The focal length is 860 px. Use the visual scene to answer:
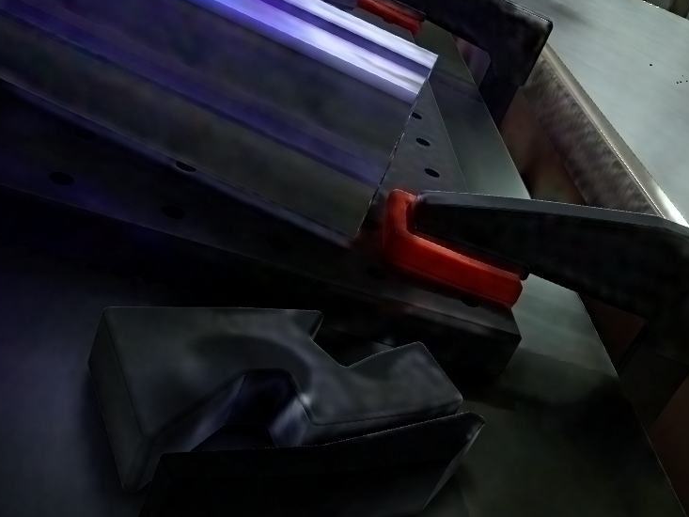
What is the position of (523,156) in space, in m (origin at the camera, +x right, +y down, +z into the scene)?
(0.116, -0.066, 0.557)

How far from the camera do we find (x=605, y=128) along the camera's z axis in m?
0.379

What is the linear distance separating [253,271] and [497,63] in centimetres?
28.3

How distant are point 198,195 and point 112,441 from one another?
3.02 inches

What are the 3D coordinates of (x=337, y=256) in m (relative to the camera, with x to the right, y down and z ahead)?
(-0.002, -0.001, 0.209)

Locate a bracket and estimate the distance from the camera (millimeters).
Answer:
(342,471), 142 millimeters

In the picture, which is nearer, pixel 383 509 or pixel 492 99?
pixel 383 509

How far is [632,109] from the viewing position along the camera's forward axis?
1.414ft

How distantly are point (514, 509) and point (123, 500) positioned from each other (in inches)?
3.09

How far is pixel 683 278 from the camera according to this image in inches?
8.95

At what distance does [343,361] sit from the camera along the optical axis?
0.196 meters

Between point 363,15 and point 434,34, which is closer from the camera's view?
point 363,15

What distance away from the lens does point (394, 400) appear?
0.543 feet

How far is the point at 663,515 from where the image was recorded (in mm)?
189

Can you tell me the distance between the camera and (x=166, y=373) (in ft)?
0.490

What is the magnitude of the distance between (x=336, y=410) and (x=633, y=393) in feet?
0.419

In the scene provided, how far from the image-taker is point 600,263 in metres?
0.226

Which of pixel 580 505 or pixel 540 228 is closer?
pixel 580 505
